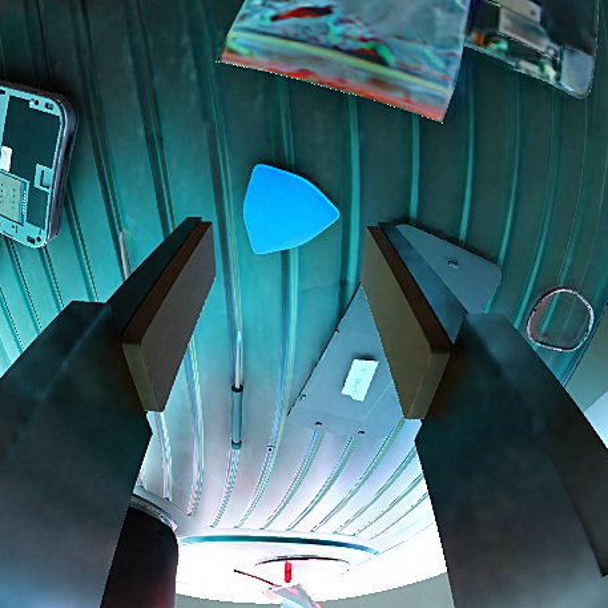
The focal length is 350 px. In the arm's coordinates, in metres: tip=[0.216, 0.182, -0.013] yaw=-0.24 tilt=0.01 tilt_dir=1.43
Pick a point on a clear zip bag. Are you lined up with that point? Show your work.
Clear zip bag: at (375, 20)
Going straight down, the gripper lands at: (289, 213)
Error right in the image ≈ 0.024 m
Error up in the image ≈ 0.063 m
Image right, in the arm's axes = (cos(yaw), sin(yaw)) = (cos(-0.24), sin(-0.24)) = (0.971, -0.238)
Image up, in the arm's axes = (-sin(yaw), cos(yaw)) = (0.238, 0.971)
Move = error right × image right + error up × image up = 0.024 × (0.971, -0.238) + 0.063 × (0.238, 0.971) = (0.038, 0.055) m
Goal = tip + move = (0.216, 0.182) + (0.038, 0.055) = (0.254, 0.237) m
Distance to move = √(0.038² + 0.055²) = 0.067 m
Lined up (within 0.02 m)? 0.067 ≥ 0.02, so no
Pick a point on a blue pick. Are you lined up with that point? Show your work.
Blue pick: at (274, 214)
Going straight down, the gripper lands at: (289, 213)
Error right in the image ≈ -0.005 m
Error up in the image ≈ 0.000 m
Image right, in the arm's axes = (cos(yaw), sin(yaw)) = (cos(-0.24), sin(-0.24)) = (0.971, -0.238)
Image up, in the arm's axes = (-sin(yaw), cos(yaw)) = (0.238, 0.971)
Move = error right × image right + error up × image up = -0.005 × (0.971, -0.238) + 0.000 × (0.238, 0.971) = (-0.005, 0.001) m
Goal = tip + move = (0.216, 0.182) + (-0.005, 0.001) = (0.211, 0.183) m
Distance to move = √((-0.005)² + 0.001²) = 0.005 m
Lined up (within 0.02 m)? 0.005 < 0.02, so yes
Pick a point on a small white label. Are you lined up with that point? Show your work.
Small white label: at (357, 375)
Going straight down, the gripper lands at: (289, 213)
Error right in the image ≈ 0.032 m
Error up in the image ≈ -0.070 m
Image right, in the arm's axes = (cos(yaw), sin(yaw)) = (cos(-0.24), sin(-0.24)) = (0.971, -0.238)
Image up, in the arm's axes = (-sin(yaw), cos(yaw)) = (0.238, 0.971)
Move = error right × image right + error up × image up = 0.032 × (0.971, -0.238) + (-0.070) × (0.238, 0.971) = (0.014, -0.076) m
Goal = tip + move = (0.216, 0.182) + (0.014, -0.076) = (0.230, 0.106) m
Distance to move = √(0.014² + (-0.076)²) = 0.077 m
Lined up (within 0.02 m)? 0.077 ≥ 0.02, so no
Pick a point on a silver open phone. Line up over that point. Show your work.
Silver open phone: at (23, 151)
Going straight down, the gripper lands at: (289, 213)
Error right in the image ≈ -0.094 m
Error up in the image ≈ 0.028 m
Image right, in the arm's axes = (cos(yaw), sin(yaw)) = (cos(-0.24), sin(-0.24)) = (0.971, -0.238)
Image up, in the arm's axes = (-sin(yaw), cos(yaw)) = (0.238, 0.971)
Move = error right × image right + error up × image up = -0.094 × (0.971, -0.238) + 0.028 × (0.238, 0.971) = (-0.085, 0.050) m
Goal = tip + move = (0.216, 0.182) + (-0.085, 0.050) = (0.131, 0.232) m
Distance to move = √((-0.085)² + 0.050²) = 0.099 m
Already lined up (within 0.02 m)? 0.099 ≥ 0.02, so no
